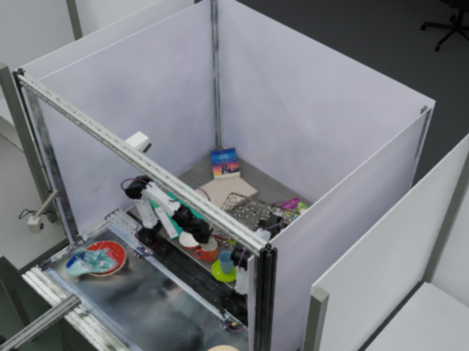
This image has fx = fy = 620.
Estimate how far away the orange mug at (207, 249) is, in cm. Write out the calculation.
Physical size ≈ 10.9 cm
Opposite edges: (203, 259), (212, 239)
Size in the image = √((212 − 203)² + (259 − 239)²) = 22 px
Depth = focal length × physical size / size in the image = 620 × 10.9 / 22 = 307.2 cm
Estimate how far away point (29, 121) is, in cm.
257.7
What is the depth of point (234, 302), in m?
2.804
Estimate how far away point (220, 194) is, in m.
3.370
